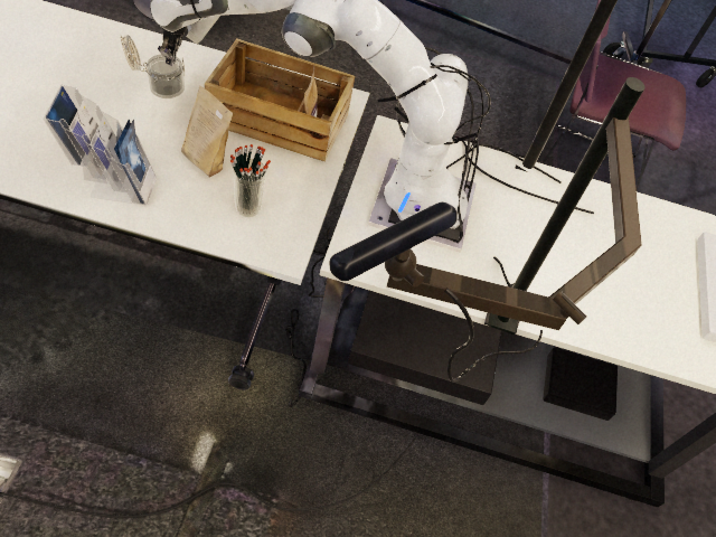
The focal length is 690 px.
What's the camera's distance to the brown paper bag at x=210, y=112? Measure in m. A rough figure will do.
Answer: 1.7 m
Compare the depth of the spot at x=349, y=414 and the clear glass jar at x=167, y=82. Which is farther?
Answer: the spot at x=349, y=414
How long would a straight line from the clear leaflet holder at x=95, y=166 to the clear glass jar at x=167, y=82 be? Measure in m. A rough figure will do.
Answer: 0.4 m
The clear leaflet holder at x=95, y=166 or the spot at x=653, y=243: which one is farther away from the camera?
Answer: the spot at x=653, y=243
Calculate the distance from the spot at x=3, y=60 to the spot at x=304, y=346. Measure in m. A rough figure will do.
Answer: 1.3 m
